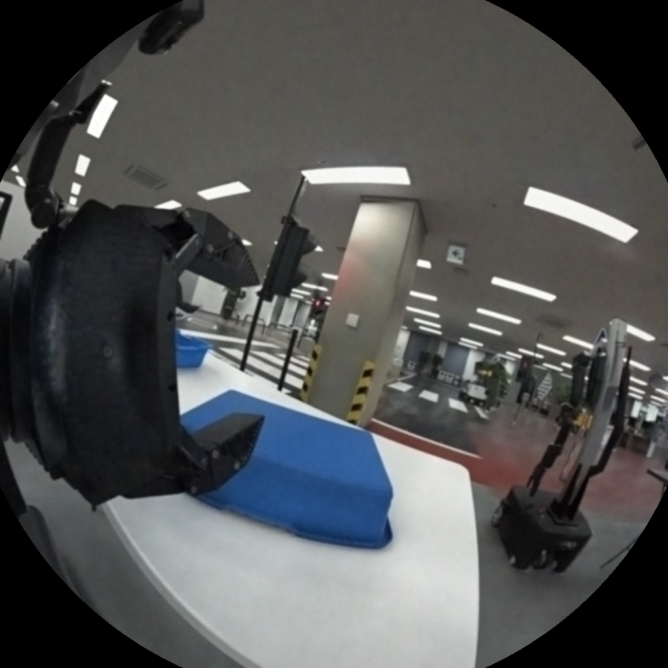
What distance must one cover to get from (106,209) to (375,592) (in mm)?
318

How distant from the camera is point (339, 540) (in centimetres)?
21.3

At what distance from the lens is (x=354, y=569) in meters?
0.18

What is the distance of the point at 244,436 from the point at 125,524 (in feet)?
0.59

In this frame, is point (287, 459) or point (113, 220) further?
point (287, 459)

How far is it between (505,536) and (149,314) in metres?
1.98

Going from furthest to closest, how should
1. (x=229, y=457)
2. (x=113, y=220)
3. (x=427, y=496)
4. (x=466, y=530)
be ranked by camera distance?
(x=427, y=496) → (x=466, y=530) → (x=229, y=457) → (x=113, y=220)

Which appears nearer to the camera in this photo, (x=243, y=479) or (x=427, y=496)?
(x=243, y=479)

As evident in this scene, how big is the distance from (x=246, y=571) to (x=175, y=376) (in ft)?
0.70

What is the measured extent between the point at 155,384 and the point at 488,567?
1740mm

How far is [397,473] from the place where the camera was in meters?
0.43

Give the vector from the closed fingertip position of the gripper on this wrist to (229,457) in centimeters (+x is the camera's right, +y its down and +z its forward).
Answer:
(0.4, 5.5, -7.8)

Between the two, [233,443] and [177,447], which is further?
[233,443]

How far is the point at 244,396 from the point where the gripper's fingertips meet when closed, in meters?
0.24

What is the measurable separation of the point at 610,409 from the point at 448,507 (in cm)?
148.6

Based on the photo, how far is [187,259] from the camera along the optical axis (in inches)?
3.79

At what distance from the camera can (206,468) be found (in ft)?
0.33

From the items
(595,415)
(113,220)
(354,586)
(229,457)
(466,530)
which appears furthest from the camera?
(595,415)

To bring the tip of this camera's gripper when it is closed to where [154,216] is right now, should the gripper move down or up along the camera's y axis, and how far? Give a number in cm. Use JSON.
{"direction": "up", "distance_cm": 6.2}

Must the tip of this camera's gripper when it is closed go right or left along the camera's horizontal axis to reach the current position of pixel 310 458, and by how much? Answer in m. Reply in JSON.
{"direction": "right", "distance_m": 0.035}

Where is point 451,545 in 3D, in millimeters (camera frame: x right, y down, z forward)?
(159, 284, 230)

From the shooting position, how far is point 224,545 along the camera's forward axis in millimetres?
168

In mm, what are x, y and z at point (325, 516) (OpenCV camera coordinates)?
(-10, 201, 228)

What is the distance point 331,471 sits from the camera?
9.92 inches

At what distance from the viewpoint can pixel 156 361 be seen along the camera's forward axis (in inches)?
2.58

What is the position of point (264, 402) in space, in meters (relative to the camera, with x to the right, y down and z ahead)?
(-0.119, 0.118, 0.410)

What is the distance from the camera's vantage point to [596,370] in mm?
893
